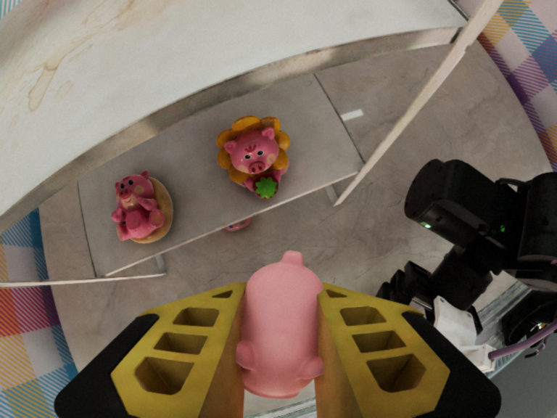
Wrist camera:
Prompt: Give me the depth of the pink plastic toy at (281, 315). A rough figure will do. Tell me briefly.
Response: Maybe 0.07 m.

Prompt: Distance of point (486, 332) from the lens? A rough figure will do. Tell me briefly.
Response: Approximately 0.35 m.

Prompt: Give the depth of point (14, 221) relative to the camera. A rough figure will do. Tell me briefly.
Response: Maybe 0.07 m.

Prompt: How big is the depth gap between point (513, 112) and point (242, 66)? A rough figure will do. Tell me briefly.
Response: Just about 0.35 m.

